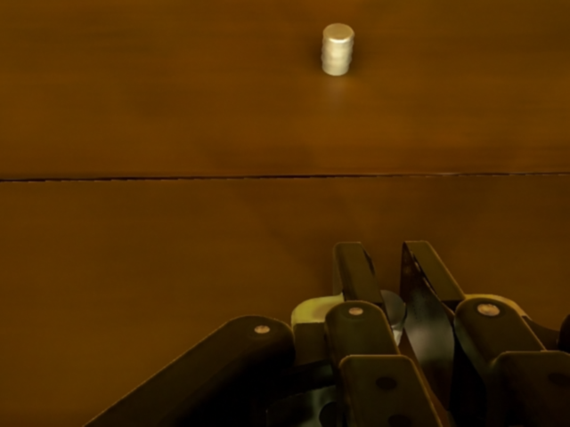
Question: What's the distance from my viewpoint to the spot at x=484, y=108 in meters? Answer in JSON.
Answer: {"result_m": 0.240}

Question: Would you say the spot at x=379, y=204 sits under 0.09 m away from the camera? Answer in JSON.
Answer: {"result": false}

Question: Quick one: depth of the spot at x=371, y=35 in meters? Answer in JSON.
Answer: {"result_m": 0.270}

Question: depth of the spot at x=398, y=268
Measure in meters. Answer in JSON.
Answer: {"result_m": 0.189}

